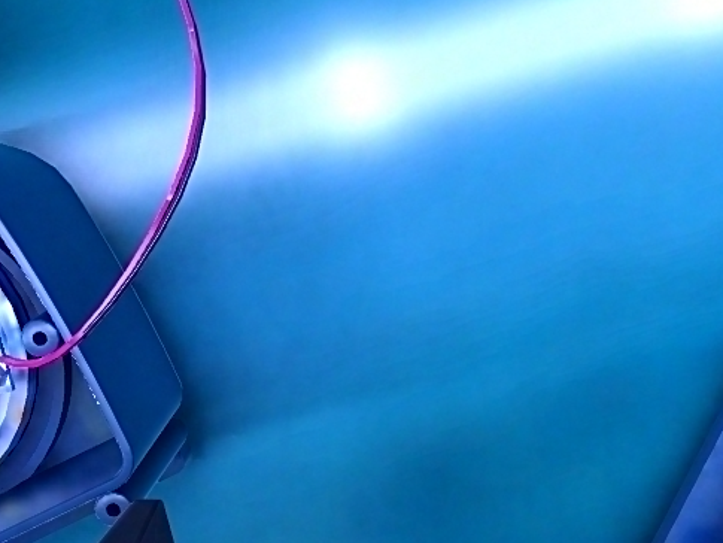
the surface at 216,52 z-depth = 18 cm
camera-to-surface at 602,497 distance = 19 cm
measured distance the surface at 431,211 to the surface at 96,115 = 6 cm
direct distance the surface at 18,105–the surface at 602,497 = 13 cm
